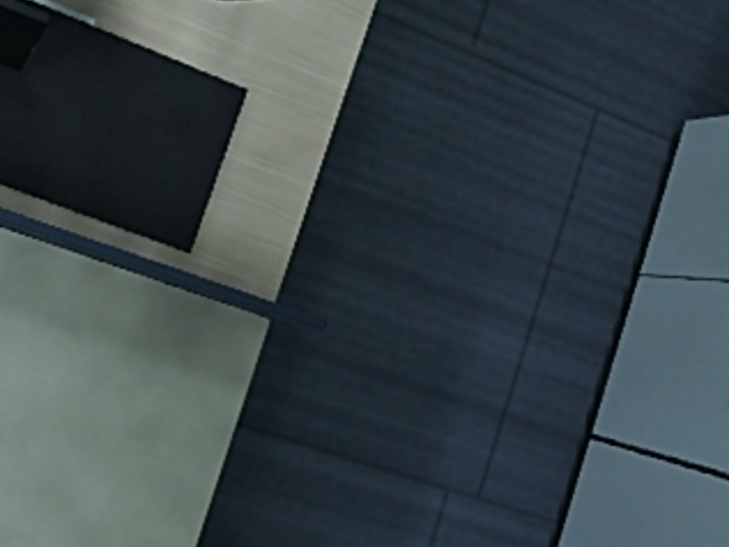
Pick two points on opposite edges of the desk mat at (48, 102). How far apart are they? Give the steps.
Actual size ~ 31.5 cm
Edges: (16, 190), (78, 21)
Size in the image = sqrt((78 - 16)**2 + (190 - 21)**2) = 180 px
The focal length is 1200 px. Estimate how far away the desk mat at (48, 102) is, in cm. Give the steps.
Depth = focal length * actual size / size in the image = 1200 * 31.5 / 180 = 210.0 cm
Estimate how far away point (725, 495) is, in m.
2.673
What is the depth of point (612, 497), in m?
3.036
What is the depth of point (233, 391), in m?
2.185
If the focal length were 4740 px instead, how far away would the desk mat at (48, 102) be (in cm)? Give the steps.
Depth = focal length * actual size / size in the image = 4740 * 31.5 / 180 = 829.5 cm
